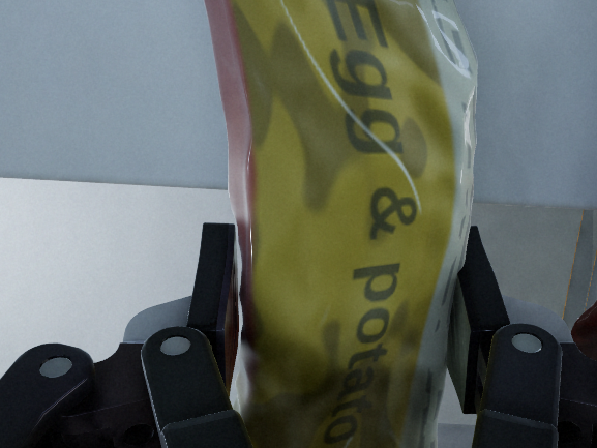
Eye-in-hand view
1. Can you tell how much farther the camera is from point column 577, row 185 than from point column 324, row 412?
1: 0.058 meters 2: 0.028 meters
1
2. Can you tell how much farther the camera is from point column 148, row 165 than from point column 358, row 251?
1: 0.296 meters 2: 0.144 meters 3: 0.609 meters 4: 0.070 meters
4
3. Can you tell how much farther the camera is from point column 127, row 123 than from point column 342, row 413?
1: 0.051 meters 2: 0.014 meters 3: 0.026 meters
1
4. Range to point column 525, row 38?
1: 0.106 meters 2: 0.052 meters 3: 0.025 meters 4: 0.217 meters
4
